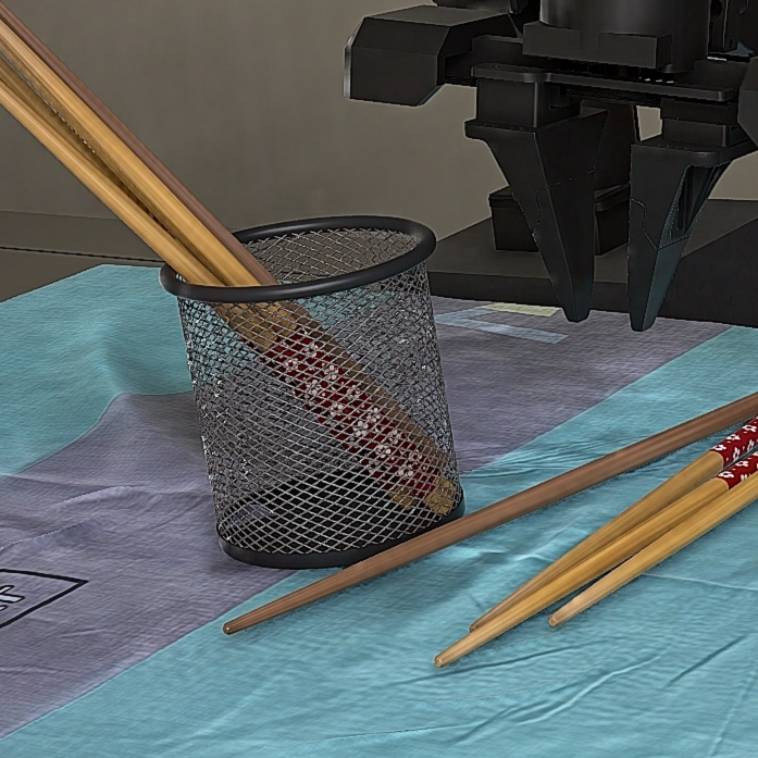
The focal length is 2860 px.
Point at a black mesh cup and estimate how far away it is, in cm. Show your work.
Position in the image: (353, 526)
Edges: (197, 406), (443, 379)
Apparent span = √((443 - 197)² + (406 - 379)²) = 247 px
Real span ≈ 8.2 cm
Depth = focal length × real span / apparent span = 2860 × 8.2 / 247 = 94.9 cm
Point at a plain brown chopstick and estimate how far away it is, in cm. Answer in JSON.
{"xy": [326, 585], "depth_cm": 90.9}
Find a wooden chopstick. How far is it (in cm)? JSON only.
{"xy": [140, 179], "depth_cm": 92.2}
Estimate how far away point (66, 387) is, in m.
1.180
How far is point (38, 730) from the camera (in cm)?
84.0
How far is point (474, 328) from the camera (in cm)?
120.1
